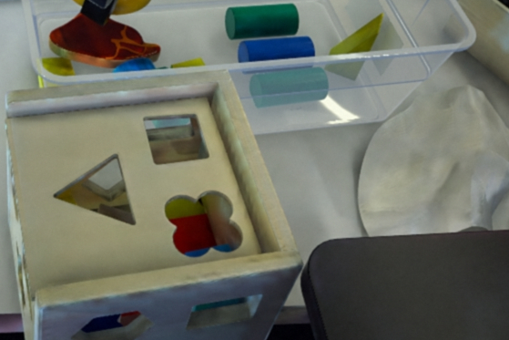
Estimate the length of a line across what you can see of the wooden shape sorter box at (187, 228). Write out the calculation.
True size ≈ 16.2 cm
Edge pixels: (12, 253), (284, 215)
Size in the image = √((284 - 12)² + (253 - 215)²) = 275 px
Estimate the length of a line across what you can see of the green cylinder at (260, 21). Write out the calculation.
True size ≈ 6.5 cm
Edge pixels: (224, 24), (298, 19)
Size in the image = √((298 - 224)² + (24 - 19)²) = 74 px
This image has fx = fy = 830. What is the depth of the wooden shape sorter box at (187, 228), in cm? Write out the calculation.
Depth = focal length · true size / size in the image = 830 · 16.2 / 275 = 48.9 cm
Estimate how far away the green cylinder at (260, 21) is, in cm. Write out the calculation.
Depth = focal length · true size / size in the image = 830 · 6.5 / 74 = 72.9 cm
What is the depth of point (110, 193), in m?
0.595
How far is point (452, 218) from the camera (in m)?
0.600
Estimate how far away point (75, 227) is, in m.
0.448
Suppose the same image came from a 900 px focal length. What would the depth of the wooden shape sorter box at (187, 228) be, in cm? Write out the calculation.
Depth = focal length · true size / size in the image = 900 · 16.2 / 275 = 53.0 cm
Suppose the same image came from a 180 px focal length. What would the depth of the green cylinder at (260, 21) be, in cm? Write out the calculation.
Depth = focal length · true size / size in the image = 180 · 6.5 / 74 = 15.8 cm
